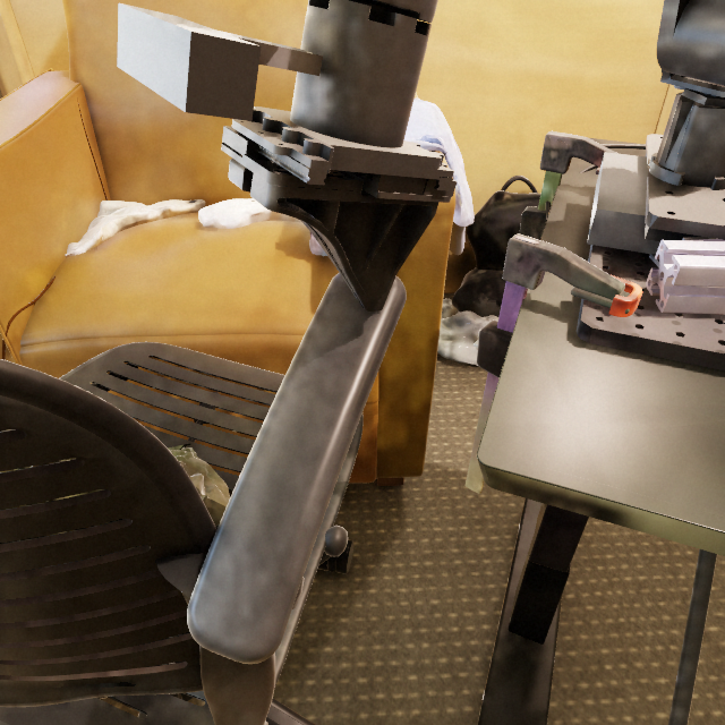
What distance separates the black office armchair at [238, 602] from the camera? 11.4 inches
depth of the spot at [34, 135] 38.7 inches
Find the distance between the spot at [472, 94] and the camera. 57.3 inches
Using depth, how far is the spot at [274, 70] from the black office armchair at [238, 602]? 44.5 inches
Given 70 inches, is the spot at [274, 70] nearer the camera than that? Yep
What depth does the camera see the spot at [723, 122] at? 17.0 inches
I'd like the distance from the camera to the spot at [387, 505]. 47.2 inches
I'd like the distance from the camera to the spot at [14, 537]. 11.1 inches
